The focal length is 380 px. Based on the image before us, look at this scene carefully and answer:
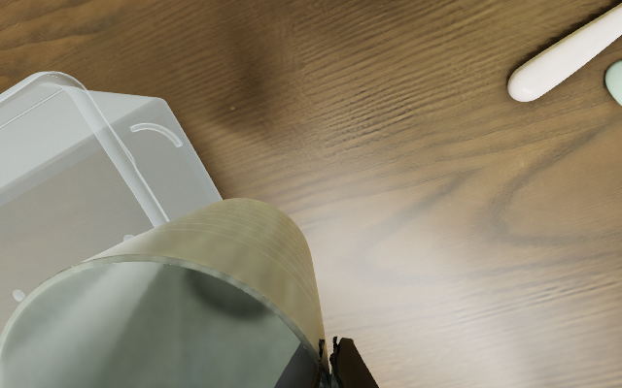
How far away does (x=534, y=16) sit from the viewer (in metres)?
0.225

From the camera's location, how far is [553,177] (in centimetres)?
24.5

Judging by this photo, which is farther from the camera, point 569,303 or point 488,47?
point 569,303

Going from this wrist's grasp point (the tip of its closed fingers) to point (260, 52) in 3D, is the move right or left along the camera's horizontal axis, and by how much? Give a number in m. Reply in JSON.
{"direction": "left", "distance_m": 0.036}

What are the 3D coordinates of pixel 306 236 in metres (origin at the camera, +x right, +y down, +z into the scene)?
(-0.003, 0.031, 0.277)

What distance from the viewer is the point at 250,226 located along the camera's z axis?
0.110m

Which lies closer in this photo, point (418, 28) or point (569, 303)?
point (418, 28)

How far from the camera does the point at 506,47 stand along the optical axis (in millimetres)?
231

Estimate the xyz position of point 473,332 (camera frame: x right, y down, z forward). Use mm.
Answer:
(119, 101, 277)

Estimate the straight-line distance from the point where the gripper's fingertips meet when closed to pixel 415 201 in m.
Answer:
0.183

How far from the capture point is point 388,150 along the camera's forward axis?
255 mm

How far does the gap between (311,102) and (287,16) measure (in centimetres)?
5.5

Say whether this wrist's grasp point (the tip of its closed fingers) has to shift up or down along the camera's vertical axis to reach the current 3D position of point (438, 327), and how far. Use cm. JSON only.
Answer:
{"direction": "down", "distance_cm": 5.8}

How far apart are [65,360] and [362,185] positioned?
0.645ft

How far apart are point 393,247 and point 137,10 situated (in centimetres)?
23.8

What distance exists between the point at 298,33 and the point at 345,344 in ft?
0.694

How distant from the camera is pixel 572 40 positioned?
0.217 m

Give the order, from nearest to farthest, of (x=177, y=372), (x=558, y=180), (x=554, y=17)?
(x=177, y=372), (x=554, y=17), (x=558, y=180)

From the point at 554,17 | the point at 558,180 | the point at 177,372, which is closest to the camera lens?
the point at 177,372

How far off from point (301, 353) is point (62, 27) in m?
0.292

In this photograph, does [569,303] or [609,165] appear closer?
[609,165]

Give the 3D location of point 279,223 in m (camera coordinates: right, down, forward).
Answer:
(-0.011, 0.010, 0.132)

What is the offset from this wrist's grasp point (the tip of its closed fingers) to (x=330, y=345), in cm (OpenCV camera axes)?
(1.2, 7.8, 20.2)

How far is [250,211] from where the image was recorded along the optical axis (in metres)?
0.127

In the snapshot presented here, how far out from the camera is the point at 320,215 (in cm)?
27.2

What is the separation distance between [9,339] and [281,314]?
6.0 centimetres

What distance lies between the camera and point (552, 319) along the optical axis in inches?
10.52
